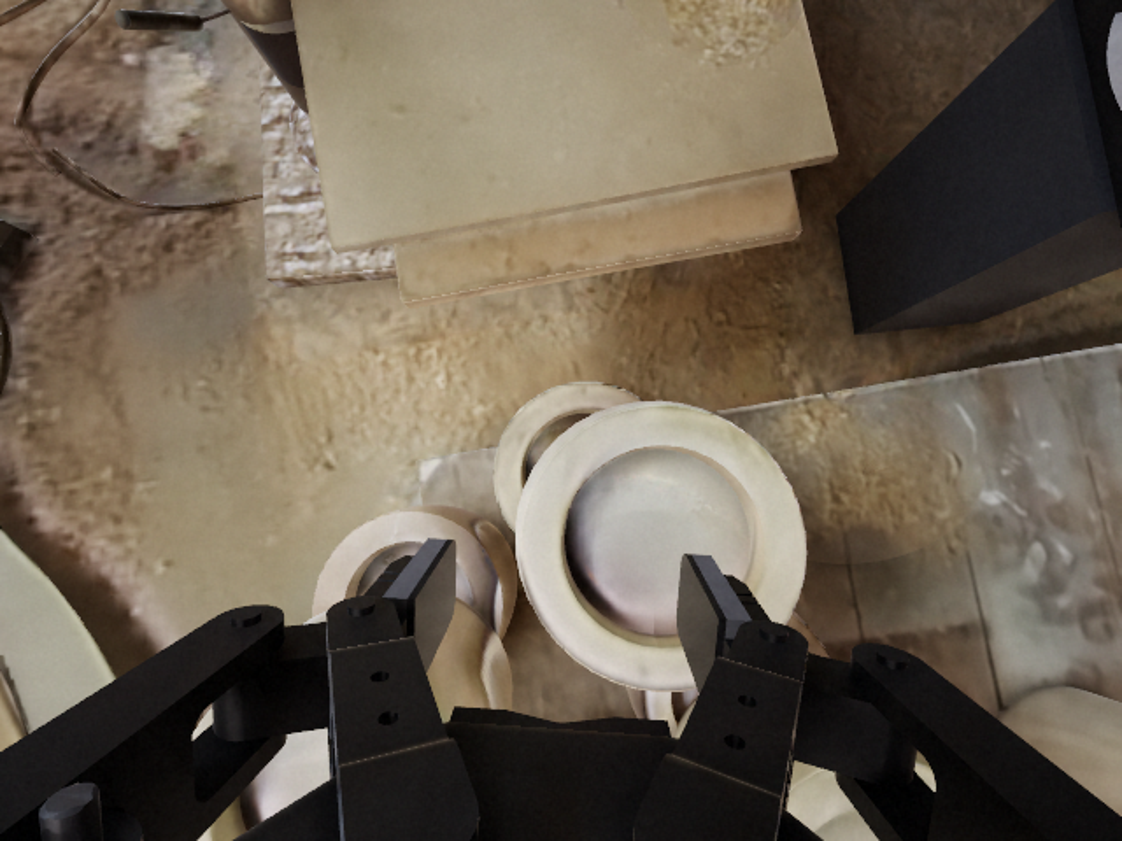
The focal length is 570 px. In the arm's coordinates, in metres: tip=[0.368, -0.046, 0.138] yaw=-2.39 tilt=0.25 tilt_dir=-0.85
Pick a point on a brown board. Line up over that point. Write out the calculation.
Brown board: at (765, 198)
Where the gripper would land: (567, 536)
Offset right in the picture ≈ 0.113 m
Offset up in the picture ≈ 0.207 m
Picture right, in the arm's axes = (cos(yaw), sin(yaw)) = (cos(-2.39), sin(-2.39)) = (-0.731, -0.683)
Picture up, in the arm's axes = (-sin(yaw), cos(yaw)) = (0.683, -0.731)
Move = offset right × picture right + offset up × picture up = 0.113 × (-0.731, -0.683) + 0.207 × (0.683, -0.731) = (0.059, -0.228) m
Target = tip + move = (0.368, -0.046) + (0.059, -0.228) = (0.427, -0.274) m
Length of the move = √(0.059² + (-0.228)²) = 0.236 m
Lined up before the move (within 0.02 m)? 0.236 ≥ 0.02, so no
